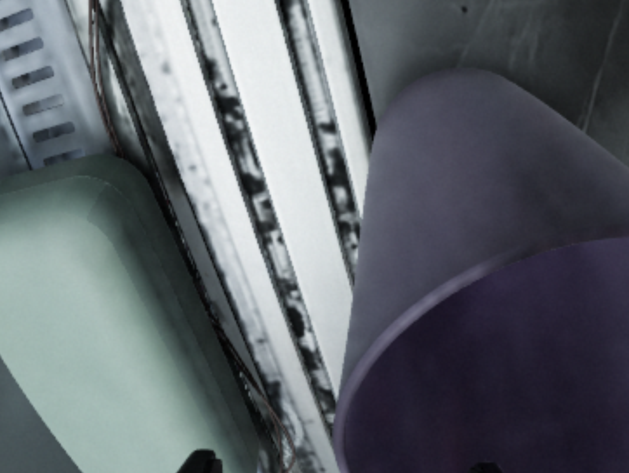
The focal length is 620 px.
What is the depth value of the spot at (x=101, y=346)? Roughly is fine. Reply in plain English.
The distance between the lens and the spot at (x=101, y=346) is 19 centimeters.
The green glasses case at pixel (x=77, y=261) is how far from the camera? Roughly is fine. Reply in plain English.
The depth of the green glasses case at pixel (x=77, y=261) is 18 centimeters.
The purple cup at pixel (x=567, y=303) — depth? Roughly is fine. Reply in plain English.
Looking through the camera, the purple cup at pixel (x=567, y=303) is about 17 centimeters away.
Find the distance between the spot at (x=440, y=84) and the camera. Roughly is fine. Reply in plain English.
From the lens, the spot at (x=440, y=84) is about 18 centimeters away.
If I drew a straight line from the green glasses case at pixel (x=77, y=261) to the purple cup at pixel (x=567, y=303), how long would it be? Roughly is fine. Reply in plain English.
The green glasses case at pixel (x=77, y=261) and the purple cup at pixel (x=567, y=303) are 15 centimeters apart.
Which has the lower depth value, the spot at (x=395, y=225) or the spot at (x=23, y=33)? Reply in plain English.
Weighing the spot at (x=395, y=225) against the spot at (x=23, y=33) for camera distance, the nearer is the spot at (x=395, y=225).
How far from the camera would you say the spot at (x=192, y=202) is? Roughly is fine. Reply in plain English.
The spot at (x=192, y=202) is at a depth of 23 centimeters.
